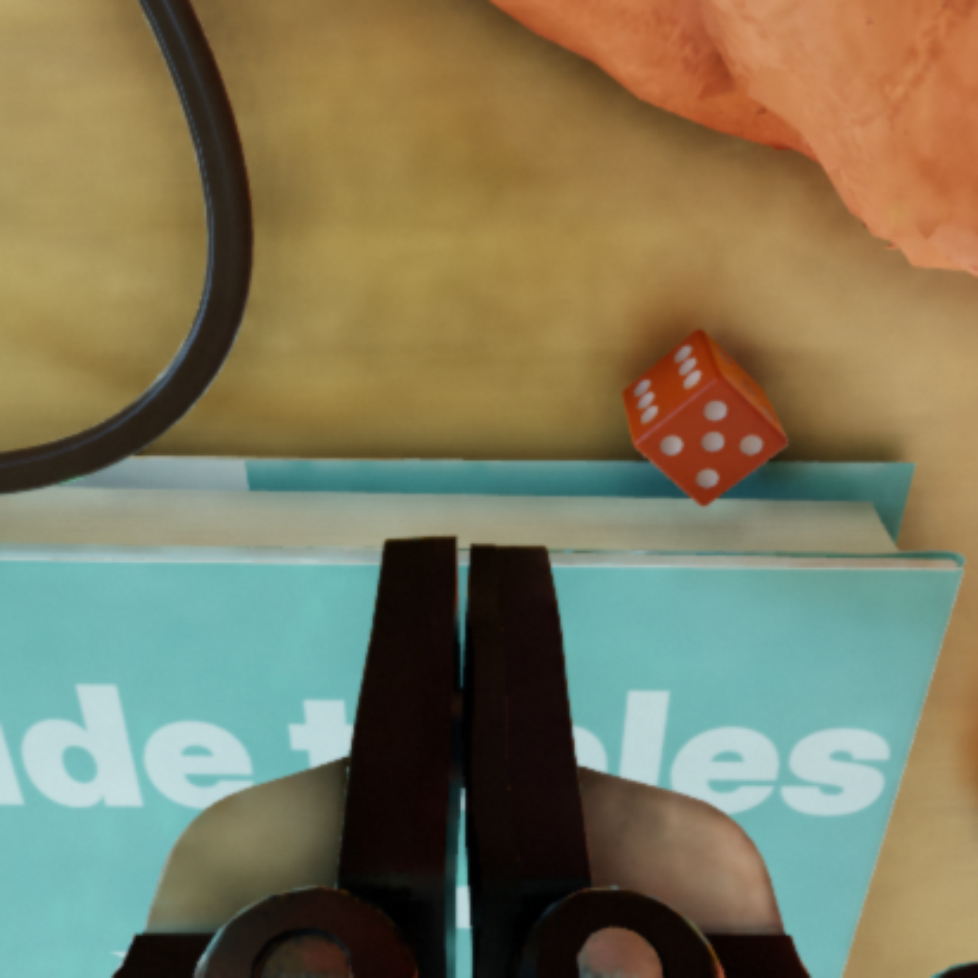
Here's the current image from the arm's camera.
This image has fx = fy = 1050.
- Tell me how the hand must move, in its own frame, to be at the spot at pixel (62, 931).
- left 67 millimeters / down 92 millimeters / forward 32 millimeters
- In the end effector's frame, what displacement reaches the spot at pixel (115, 770)?
- left 51 millimeters / down 54 millimeters / forward 31 millimeters
- Which way should you move, and how far in each direction, so you point directly at the spot at pixel (741, 772)?
- right 40 millimeters / down 53 millimeters
- What distance along the pointing axis separates the jaws from the spot at pixel (741, 772)?
- 30 millimeters
